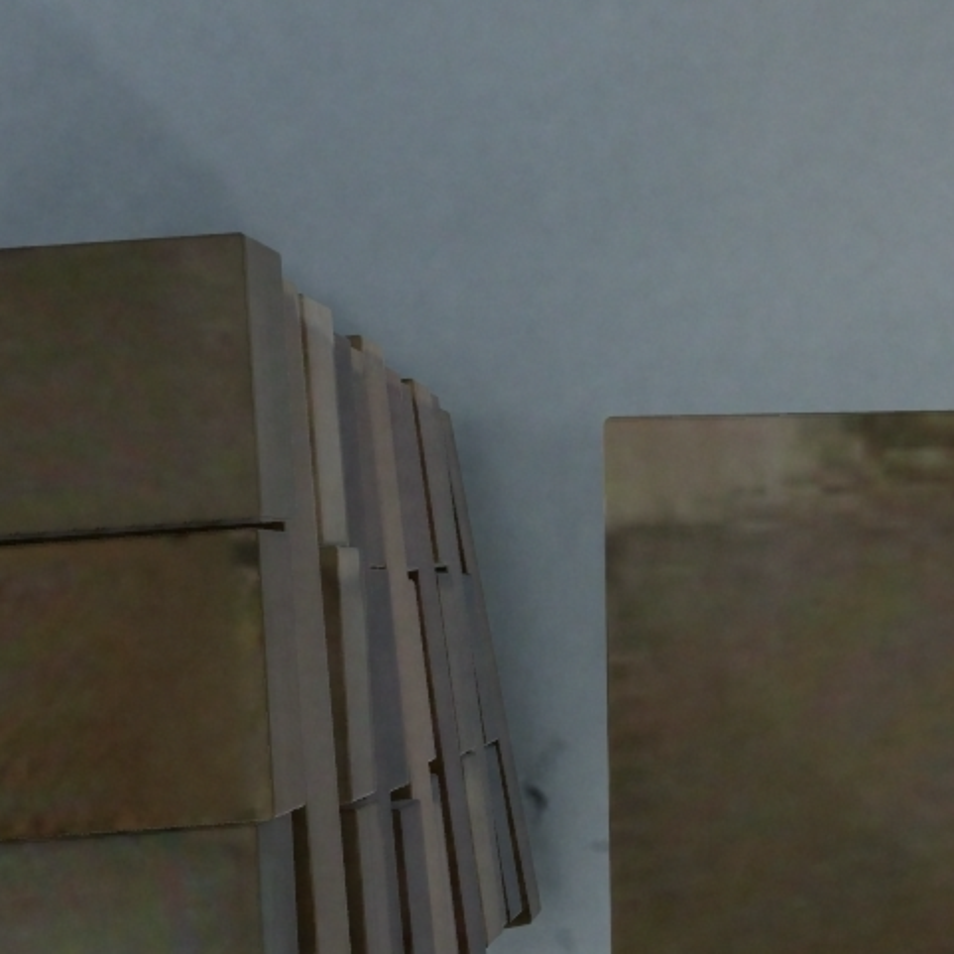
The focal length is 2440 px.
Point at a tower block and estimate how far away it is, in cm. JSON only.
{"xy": [338, 599], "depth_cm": 21.2}
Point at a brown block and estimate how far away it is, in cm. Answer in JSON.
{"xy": [24, 675], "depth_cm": 18.6}
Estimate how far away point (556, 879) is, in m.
0.34
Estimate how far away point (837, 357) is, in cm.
34.3
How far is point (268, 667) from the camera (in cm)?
18.7
